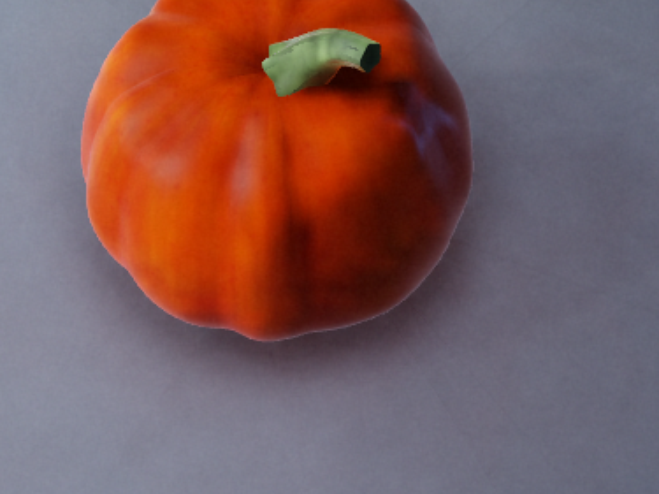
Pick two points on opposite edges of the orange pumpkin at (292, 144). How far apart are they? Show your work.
True span ≈ 7.8 cm
Edges: (86, 186), (467, 110)
Span in the image = √((467 − 86)² + (186 − 110)²) = 389 px
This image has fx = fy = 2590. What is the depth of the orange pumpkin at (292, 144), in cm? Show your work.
Distance = focal length × true span / span in the image = 2590 × 7.8 / 389 = 51.9 cm
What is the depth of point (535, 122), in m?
0.571
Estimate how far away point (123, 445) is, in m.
0.520
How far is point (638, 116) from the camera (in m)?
0.571
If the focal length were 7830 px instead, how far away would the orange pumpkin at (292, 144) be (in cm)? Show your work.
Distance = focal length × true span / span in the image = 7830 × 7.8 / 389 = 157.0 cm
